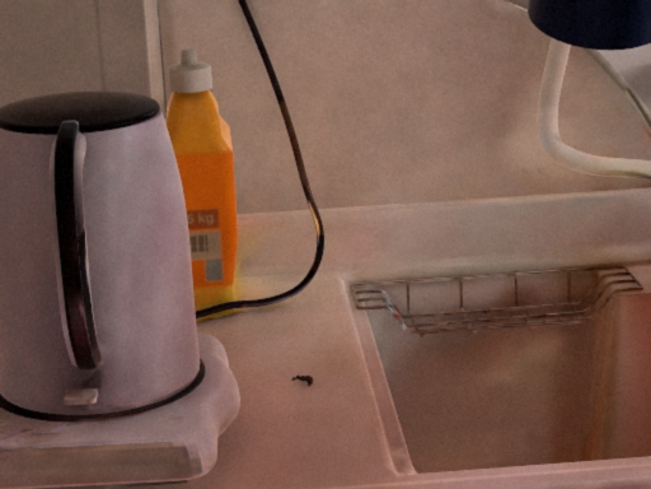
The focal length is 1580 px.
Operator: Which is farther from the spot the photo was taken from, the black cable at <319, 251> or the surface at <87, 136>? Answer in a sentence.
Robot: When the black cable at <319, 251> and the surface at <87, 136> are compared by camera distance, the farther is the black cable at <319, 251>.
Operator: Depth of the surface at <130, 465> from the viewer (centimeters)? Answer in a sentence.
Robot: Looking through the camera, the surface at <130, 465> is about 115.4 cm away.
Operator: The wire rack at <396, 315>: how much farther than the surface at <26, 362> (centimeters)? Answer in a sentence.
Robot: The front-to-back separation from the surface at <26, 362> back to the wire rack at <396, 315> is 41.4 cm.
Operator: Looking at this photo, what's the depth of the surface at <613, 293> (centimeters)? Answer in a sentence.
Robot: The depth at the surface at <613, 293> is 161.2 cm.
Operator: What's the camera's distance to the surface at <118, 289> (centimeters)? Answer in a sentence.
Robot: The range from the camera to the surface at <118, 289> is 116.6 cm.
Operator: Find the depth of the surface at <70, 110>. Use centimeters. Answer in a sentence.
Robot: The camera's distance to the surface at <70, 110> comes out to 116.8 cm.
